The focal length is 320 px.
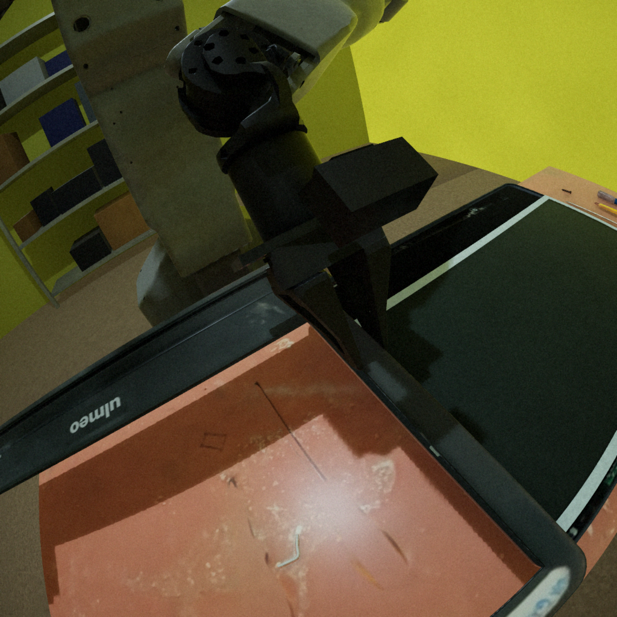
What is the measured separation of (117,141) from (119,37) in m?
0.175

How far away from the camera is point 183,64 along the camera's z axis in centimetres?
14.1

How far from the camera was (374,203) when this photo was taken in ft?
0.325

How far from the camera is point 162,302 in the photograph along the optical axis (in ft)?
2.507

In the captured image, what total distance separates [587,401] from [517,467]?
0.087 meters

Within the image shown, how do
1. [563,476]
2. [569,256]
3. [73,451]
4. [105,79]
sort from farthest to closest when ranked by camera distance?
[105,79] → [569,256] → [73,451] → [563,476]

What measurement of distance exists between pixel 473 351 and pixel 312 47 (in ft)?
0.891

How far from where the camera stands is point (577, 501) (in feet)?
0.423

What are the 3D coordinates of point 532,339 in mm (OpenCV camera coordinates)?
(201, 28, 234)

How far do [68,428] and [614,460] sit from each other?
1.478 feet

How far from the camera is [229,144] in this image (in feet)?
0.532

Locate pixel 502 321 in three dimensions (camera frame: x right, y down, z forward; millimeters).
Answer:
(181, 12, 258)

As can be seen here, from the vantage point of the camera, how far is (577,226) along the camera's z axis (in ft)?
1.076

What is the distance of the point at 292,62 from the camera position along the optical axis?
0.539 ft

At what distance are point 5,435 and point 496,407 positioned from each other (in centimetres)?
48.4

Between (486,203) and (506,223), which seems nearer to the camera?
(506,223)

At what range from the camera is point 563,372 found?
0.660ft

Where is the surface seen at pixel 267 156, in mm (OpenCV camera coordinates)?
(-23, -85, 162)

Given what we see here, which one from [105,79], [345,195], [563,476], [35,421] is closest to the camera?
[345,195]

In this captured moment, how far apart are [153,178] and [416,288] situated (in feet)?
1.484

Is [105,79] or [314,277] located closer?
[314,277]

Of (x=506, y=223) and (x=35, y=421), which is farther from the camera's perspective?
(x=506, y=223)

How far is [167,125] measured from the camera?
430 mm
